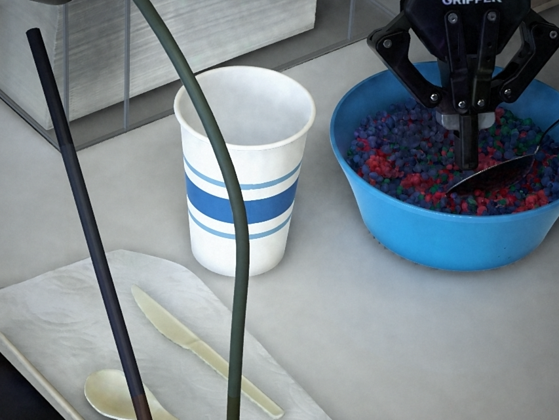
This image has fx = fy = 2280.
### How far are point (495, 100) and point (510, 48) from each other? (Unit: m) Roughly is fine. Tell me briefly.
Measured in 3D, the distance from point (495, 100) to point (510, 48) is 0.2m.

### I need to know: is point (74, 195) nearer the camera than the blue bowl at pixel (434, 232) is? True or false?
True.

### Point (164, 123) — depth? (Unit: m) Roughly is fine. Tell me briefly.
Looking through the camera, point (164, 123) is about 1.6m away.

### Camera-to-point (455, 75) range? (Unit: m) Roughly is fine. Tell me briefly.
In camera coordinates, point (455, 75) has a depth of 1.5m.

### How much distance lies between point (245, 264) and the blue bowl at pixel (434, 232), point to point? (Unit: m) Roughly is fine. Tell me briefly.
Measured point to point, point (245, 264) and the blue bowl at pixel (434, 232) are 0.9m apart.

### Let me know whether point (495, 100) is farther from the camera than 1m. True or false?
True.

